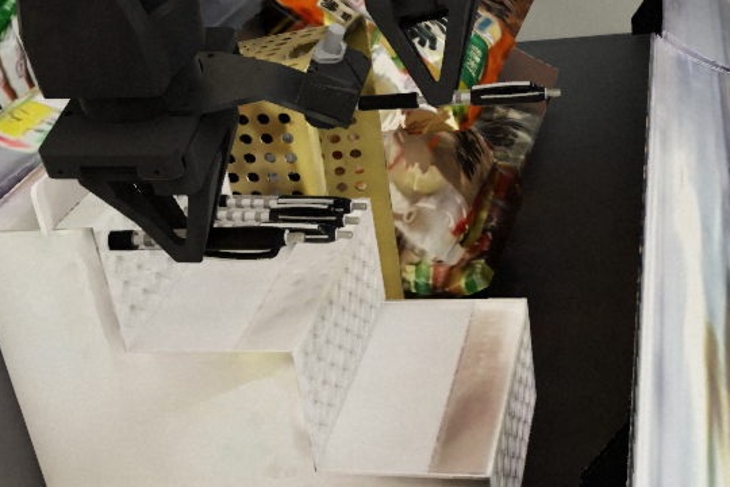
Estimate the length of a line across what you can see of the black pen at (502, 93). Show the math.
True size ≈ 6.8 cm
Endpoints: (453, 97), (560, 90)
Size in the image = √((560 - 453)² + (97 - 90)²) = 107 px
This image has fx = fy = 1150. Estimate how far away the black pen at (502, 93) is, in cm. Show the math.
Distance = focal length · true size / size in the image = 1150 · 6.8 / 107 = 73.1 cm
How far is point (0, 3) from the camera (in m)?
1.044
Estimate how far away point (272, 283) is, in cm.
64.6
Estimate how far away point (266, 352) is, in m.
0.581
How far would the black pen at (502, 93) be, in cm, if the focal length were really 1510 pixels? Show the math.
Distance = focal length · true size / size in the image = 1510 · 6.8 / 107 = 96.0 cm
